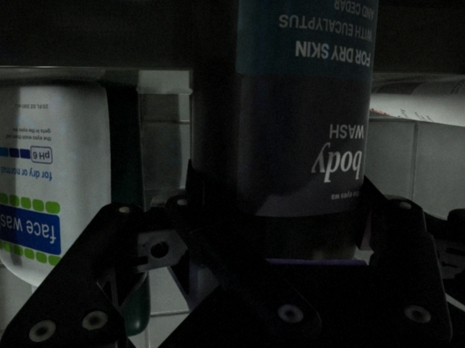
[request] Estimate depth: the white tube @ 440,106. Report lengths in cm. Reply in plain English.
[reply] Its depth is about 22.6 cm.
[request] Horizontal and vertical move so the jaws point at the white tube @ 440,106, in cm? Reply in plain English.
[reply] Shift 11.6 cm right and 1.7 cm up.
